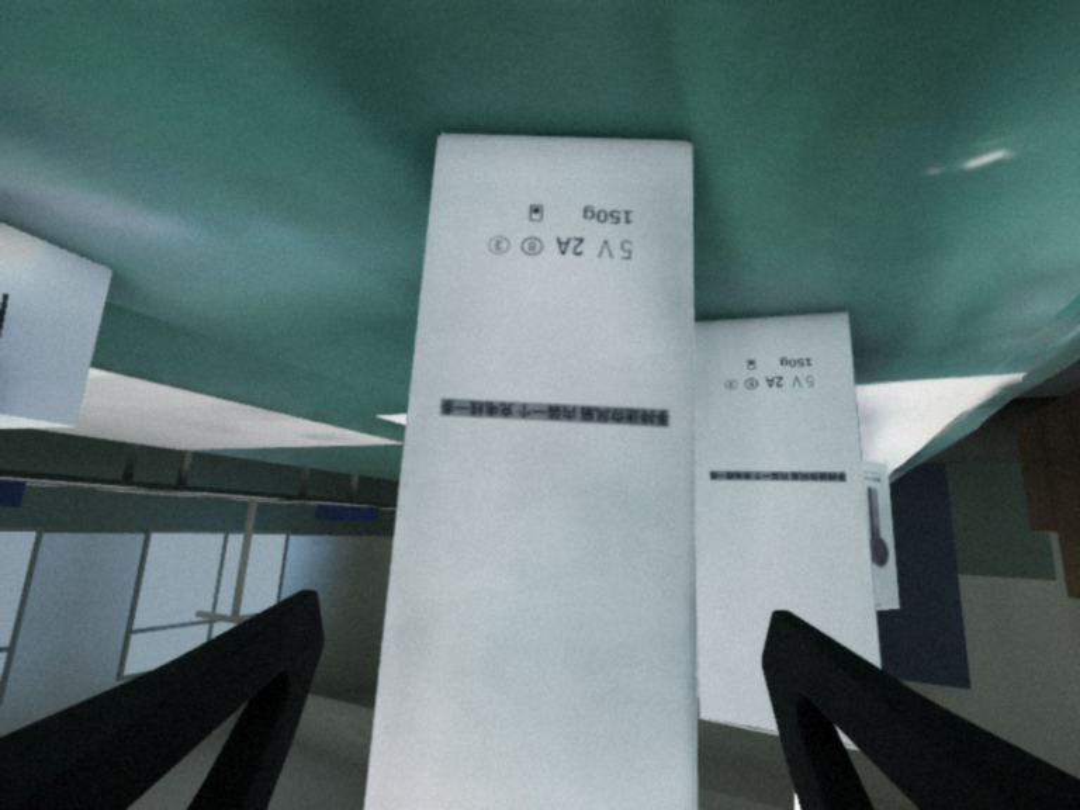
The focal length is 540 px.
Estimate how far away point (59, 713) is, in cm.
6.3
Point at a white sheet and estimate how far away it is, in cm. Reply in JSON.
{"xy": [903, 407], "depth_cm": 41.4}
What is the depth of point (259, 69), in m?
0.129
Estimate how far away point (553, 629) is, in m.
0.118
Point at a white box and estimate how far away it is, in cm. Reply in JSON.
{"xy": [571, 643], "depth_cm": 11.7}
